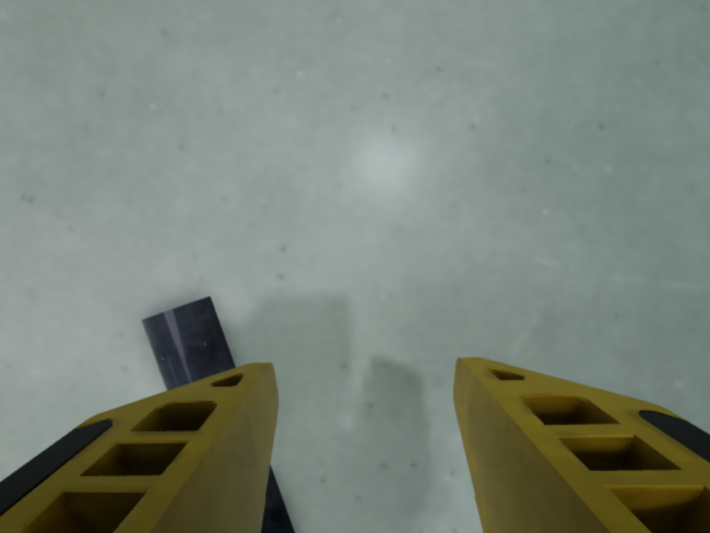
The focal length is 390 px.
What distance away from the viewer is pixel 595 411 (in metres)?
0.066

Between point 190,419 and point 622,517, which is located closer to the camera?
point 622,517

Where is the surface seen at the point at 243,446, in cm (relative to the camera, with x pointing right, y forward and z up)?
(-2.1, 7.1, -3.3)

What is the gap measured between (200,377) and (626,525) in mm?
158

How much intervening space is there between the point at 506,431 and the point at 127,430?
61 mm

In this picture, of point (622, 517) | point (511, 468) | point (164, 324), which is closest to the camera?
point (622, 517)

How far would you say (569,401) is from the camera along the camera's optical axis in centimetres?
7.1

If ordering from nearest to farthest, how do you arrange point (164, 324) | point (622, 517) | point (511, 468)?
point (622, 517)
point (511, 468)
point (164, 324)

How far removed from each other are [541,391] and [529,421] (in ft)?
0.039

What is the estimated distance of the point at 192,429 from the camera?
74 millimetres

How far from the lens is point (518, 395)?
0.070 metres

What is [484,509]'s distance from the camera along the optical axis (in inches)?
3.10

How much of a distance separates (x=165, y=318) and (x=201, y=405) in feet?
0.352

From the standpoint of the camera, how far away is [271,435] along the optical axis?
91mm

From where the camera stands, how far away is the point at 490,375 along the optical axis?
8.0 centimetres

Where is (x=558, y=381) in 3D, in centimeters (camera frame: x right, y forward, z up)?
(3.8, 7.6, -2.2)

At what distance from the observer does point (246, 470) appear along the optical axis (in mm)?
72

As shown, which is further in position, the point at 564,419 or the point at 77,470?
the point at 564,419

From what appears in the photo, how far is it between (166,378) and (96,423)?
11.5cm

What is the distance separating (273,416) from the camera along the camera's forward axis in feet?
0.304

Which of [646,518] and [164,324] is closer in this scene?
[646,518]

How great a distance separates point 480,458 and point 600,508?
0.126 feet

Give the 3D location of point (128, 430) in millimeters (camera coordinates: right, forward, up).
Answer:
(-36, 61, -27)
